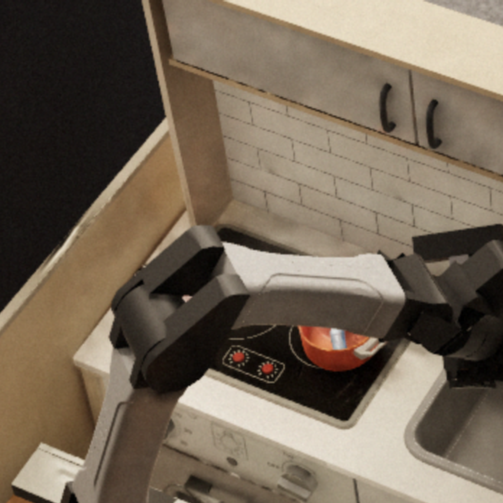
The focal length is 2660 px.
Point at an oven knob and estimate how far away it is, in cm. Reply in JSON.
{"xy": [297, 484], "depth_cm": 275.5}
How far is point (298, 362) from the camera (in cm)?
278.5
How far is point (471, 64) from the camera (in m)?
2.464
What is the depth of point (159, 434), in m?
2.434
